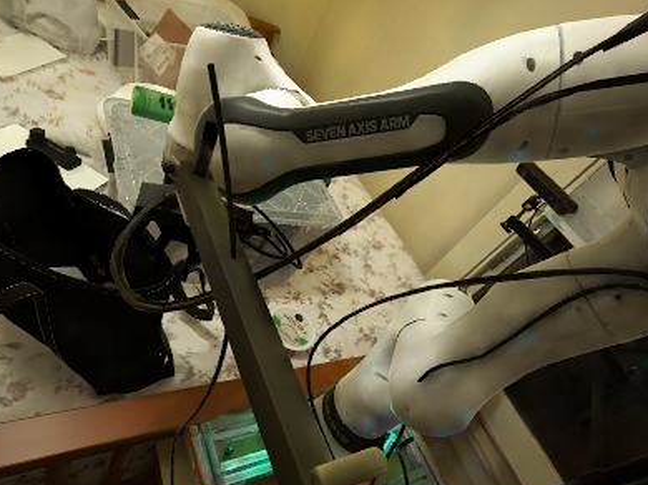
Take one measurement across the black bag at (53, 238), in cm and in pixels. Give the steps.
Physical size ~ 35.0 cm
Edge pixels: (51, 157), (58, 358)
Size in pixels = sqrt((58 - 51)**2 + (358 - 157)**2) = 201 px
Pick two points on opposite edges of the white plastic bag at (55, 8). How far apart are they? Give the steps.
Physical size ~ 28.6 cm
Edge pixels: (11, 13), (95, 4)
Size in pixels = sqrt((95 - 11)**2 + (13 - 4)**2) = 84 px
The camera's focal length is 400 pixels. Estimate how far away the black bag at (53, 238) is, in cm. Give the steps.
Depth = focal length * physical size / size in pixels = 400 * 35.0 / 201 = 69.7 cm
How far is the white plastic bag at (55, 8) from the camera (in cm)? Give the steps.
Depth = focal length * physical size / size in pixels = 400 * 28.6 / 84 = 136.2 cm
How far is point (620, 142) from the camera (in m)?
0.32
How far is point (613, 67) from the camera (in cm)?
29.4
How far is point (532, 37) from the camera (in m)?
0.32
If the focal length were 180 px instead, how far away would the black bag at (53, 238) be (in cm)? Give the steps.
Depth = focal length * physical size / size in pixels = 180 * 35.0 / 201 = 31.3 cm
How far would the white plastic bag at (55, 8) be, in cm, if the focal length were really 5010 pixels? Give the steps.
Depth = focal length * physical size / size in pixels = 5010 * 28.6 / 84 = 1705.8 cm
